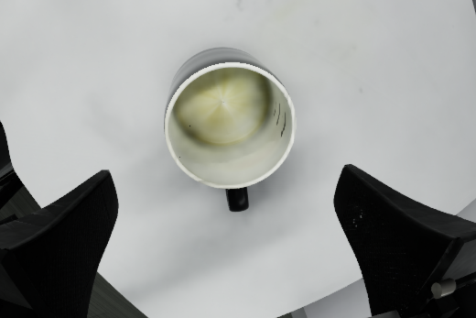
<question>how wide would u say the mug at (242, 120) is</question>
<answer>9.3 cm</answer>
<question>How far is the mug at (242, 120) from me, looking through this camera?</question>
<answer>25.5 cm</answer>
